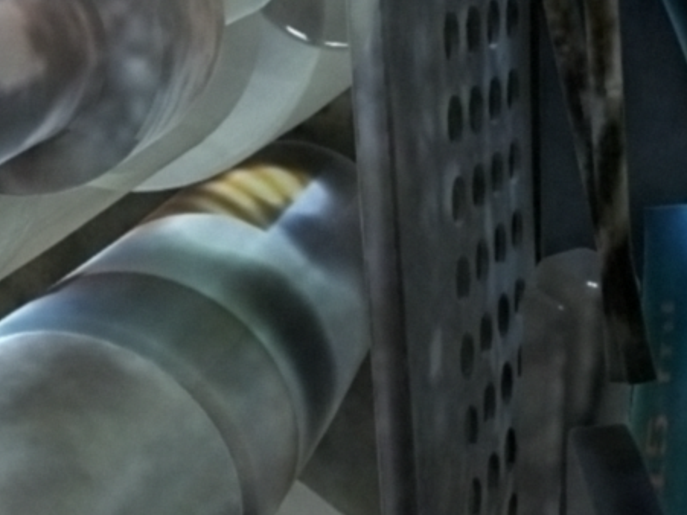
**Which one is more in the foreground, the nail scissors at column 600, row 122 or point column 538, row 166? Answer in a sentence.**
Pretty sure it's the nail scissors at column 600, row 122.

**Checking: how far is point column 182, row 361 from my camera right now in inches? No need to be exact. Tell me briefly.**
Somewhere near 5 inches.

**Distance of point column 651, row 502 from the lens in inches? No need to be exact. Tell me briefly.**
About 6 inches from the camera.

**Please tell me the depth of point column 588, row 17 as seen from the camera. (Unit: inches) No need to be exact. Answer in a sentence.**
Its depth is about 6 inches.

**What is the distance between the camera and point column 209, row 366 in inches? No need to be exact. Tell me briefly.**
Roughly 5 inches.

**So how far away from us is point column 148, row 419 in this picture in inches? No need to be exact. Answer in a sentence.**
It's 4 inches away.

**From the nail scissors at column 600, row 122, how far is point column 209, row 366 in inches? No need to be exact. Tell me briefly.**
About 2 inches.

